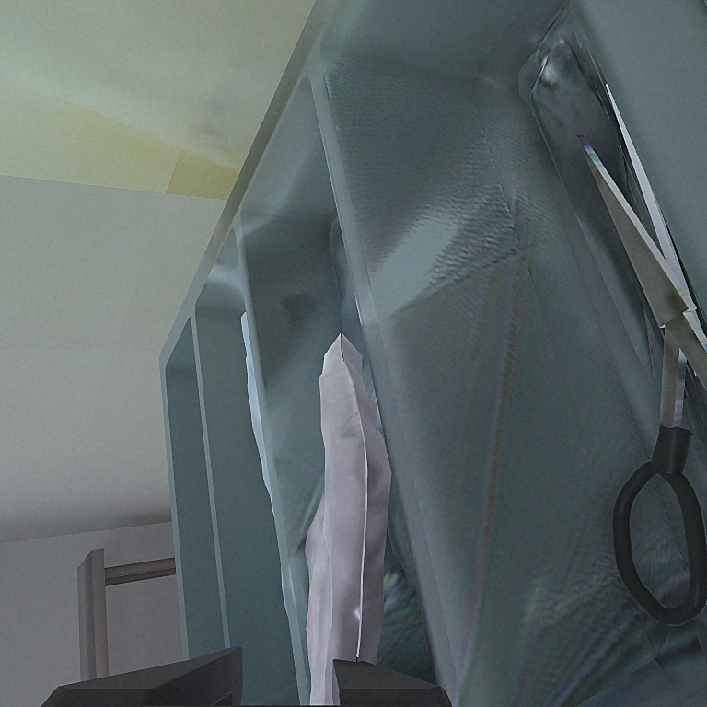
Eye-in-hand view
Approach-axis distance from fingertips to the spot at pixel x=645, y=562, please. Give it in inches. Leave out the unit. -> 1
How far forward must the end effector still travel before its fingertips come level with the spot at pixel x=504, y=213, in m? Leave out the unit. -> 0.08
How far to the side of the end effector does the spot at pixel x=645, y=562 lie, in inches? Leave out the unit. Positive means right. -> 5
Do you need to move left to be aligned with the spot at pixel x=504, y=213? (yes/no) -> No.
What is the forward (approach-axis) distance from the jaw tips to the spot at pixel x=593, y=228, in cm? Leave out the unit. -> 4
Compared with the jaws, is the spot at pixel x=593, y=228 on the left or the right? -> right
